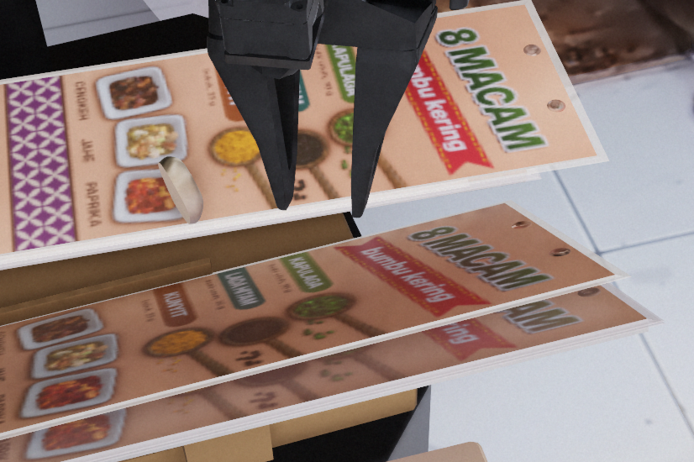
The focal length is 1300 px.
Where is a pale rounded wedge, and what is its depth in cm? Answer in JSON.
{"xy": [191, 201], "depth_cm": 59.2}
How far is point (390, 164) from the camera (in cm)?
63.4
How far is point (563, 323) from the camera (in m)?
0.498
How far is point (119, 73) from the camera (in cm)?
68.5
